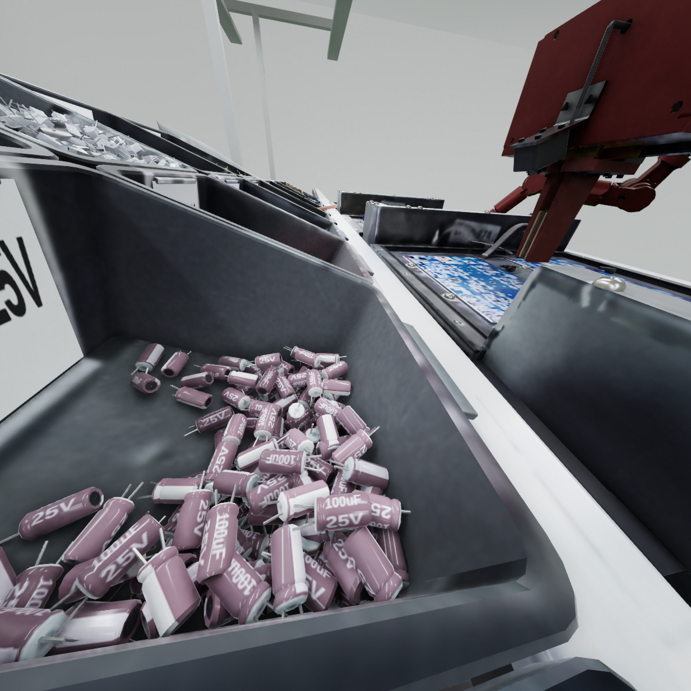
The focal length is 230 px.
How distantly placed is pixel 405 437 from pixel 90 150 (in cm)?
19.0

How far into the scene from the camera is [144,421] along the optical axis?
0.273ft

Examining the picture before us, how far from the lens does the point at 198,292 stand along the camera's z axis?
0.345 feet

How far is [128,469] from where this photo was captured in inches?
2.79

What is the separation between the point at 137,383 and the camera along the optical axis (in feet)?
0.286

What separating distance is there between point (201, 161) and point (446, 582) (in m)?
0.376

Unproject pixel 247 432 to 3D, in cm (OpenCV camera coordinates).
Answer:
(-3.8, 3.4, 9.1)

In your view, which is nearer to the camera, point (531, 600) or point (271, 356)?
point (531, 600)

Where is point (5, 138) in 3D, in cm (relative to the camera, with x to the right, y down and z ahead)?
(-10.5, -6.4, 7.5)

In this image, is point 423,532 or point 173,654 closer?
point 173,654

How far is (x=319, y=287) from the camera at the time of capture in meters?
0.113

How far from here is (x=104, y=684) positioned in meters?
0.013

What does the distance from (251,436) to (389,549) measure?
66 millimetres

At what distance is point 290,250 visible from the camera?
10.6 cm

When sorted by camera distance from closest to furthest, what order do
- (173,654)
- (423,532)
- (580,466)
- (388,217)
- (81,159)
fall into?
(173,654) → (423,532) → (580,466) → (81,159) → (388,217)

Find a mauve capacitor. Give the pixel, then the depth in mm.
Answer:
[98, 582], 43 mm

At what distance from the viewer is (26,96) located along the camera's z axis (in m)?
0.148

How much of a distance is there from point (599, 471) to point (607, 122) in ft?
0.702
